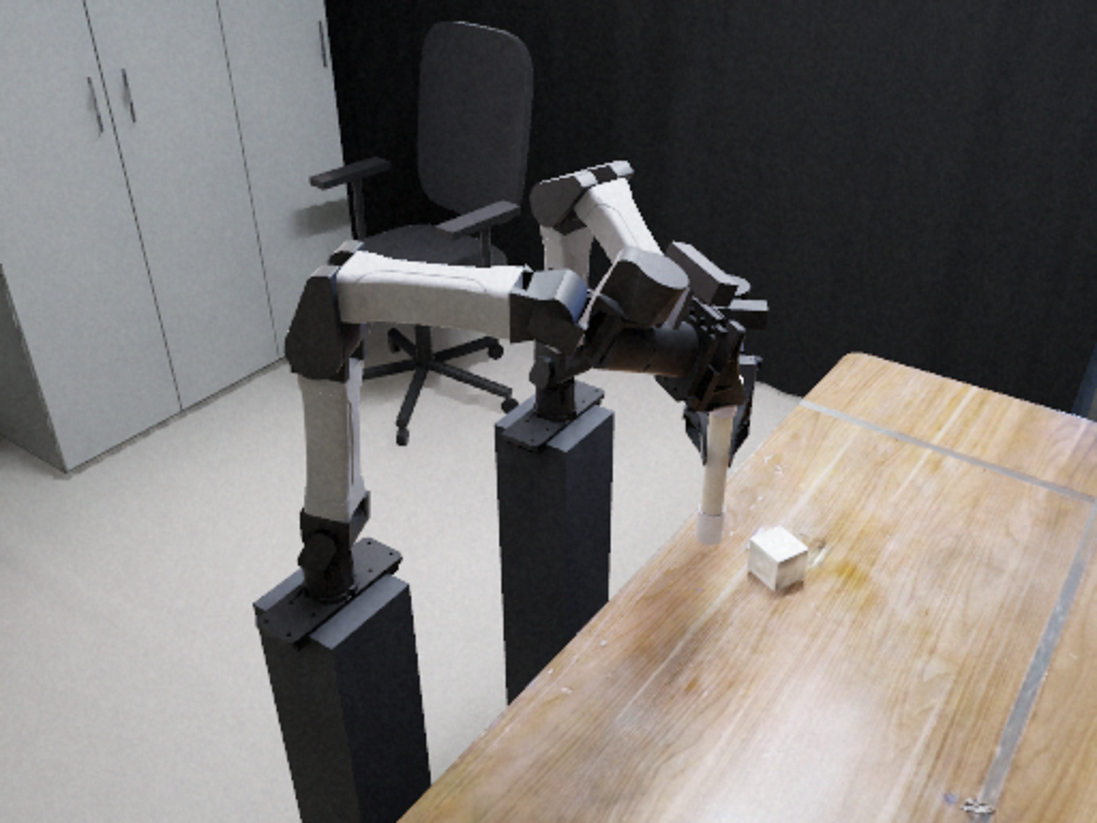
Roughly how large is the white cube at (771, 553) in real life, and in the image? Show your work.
True span: about 8.1 cm
Endpoints: (753, 538), (801, 578)
Apparent span = sqrt((801 - 753)^2 + (578 - 538)^2) = 62 px
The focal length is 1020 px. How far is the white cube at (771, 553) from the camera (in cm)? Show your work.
Distance = focal length * true span / apparent span = 1020 * 8.1 / 62 = 133.3 cm
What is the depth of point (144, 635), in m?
2.455
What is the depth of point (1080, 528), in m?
1.398
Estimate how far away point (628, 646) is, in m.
1.221
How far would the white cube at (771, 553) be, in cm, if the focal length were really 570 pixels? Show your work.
Distance = focal length * true span / apparent span = 570 * 8.1 / 62 = 74.5 cm
